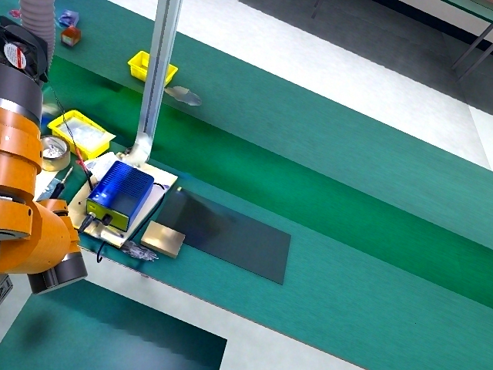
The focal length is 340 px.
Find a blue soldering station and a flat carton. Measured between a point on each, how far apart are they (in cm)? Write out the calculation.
Blue soldering station: at (111, 192), depth ≈ 86.7 cm
Flat carton: at (153, 237), depth ≈ 91.0 cm
Gap across the image ≈ 15.8 cm
Depth gap = 91.0 - 86.7 = 4.3 cm
Distance = √(gap across the image² + depth gap²) = √(15.8² + 4.3²) = 16.4 cm
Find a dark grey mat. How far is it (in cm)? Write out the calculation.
Position in the image: (212, 236)
Edges: (162, 206), (287, 260)
Size in pixels = √((287 - 162)² + (260 - 206)²) = 136 px
Physical size ≈ 40.0 cm
Distance = focal length × physical size / size in pixels = 340 × 40.0 / 136 = 100.0 cm
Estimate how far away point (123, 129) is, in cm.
114.3
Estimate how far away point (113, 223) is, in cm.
88.1
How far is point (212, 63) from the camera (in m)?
1.527
